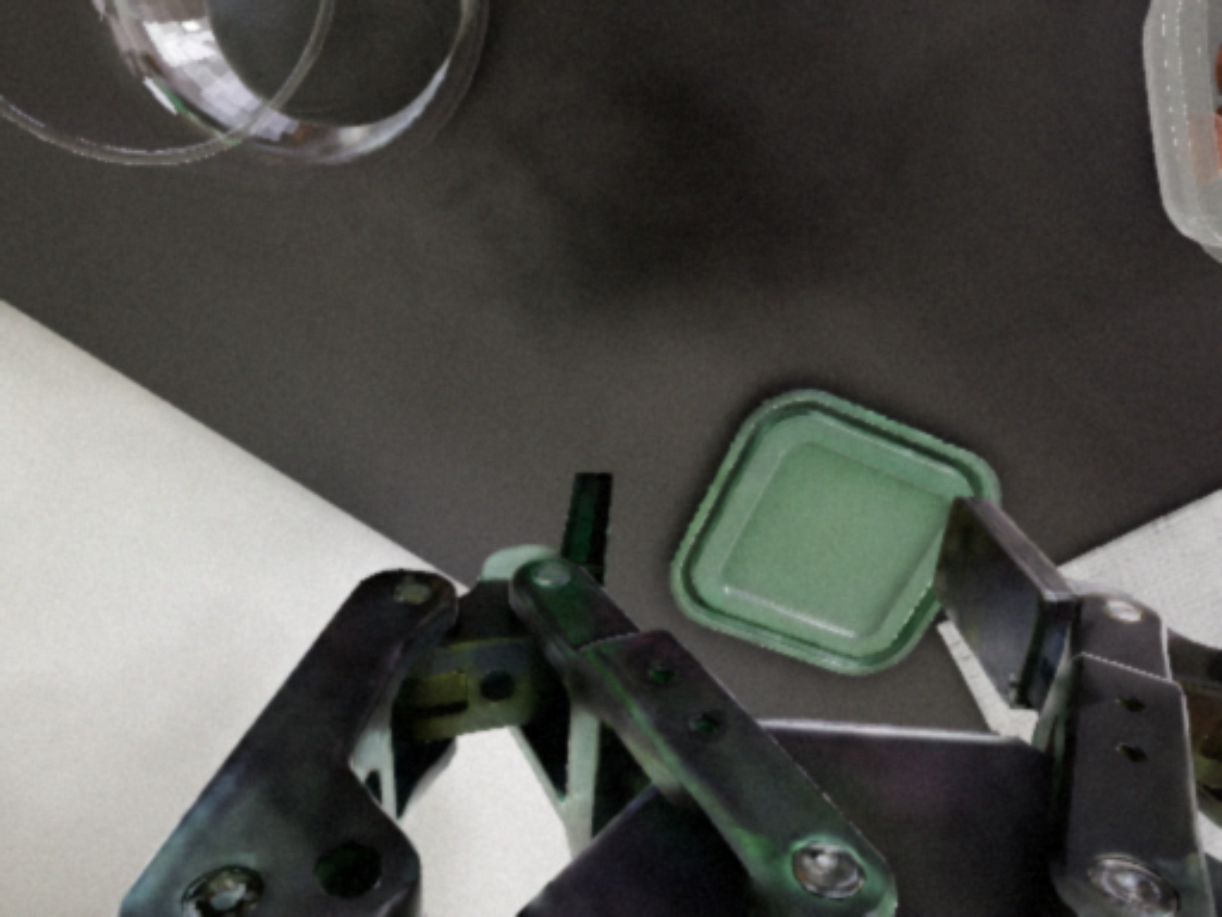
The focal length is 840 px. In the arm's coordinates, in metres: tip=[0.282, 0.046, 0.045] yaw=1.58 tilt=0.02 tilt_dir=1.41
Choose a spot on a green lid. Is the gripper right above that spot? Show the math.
Green lid: at (846, 545)
Where the gripper would land: (715, 369)
Offset right in the picture: about 0.049 m
Offset up in the picture: about -0.056 m
Picture right, in the arm's axes = (cos(yaw), sin(yaw)) = (cos(1.58), sin(1.58)) = (-0.009, 1.000)
Picture up, in the arm's axes = (-sin(yaw), cos(yaw)) = (-1.000, -0.009)
Move = offset right * picture right + offset up * picture up = 0.049 * (-0.009, 1.000) + (-0.056) * (-1.000, -0.009) = (0.056, 0.050) m
Target = tip + move = (0.282, 0.046) + (0.056, 0.050) = (0.338, 0.096) m
Length of the move = sqrt(0.056^2 + 0.050^2) = 0.075 m
Lined up (within 0.02 m)? 0.075 >= 0.02, so no
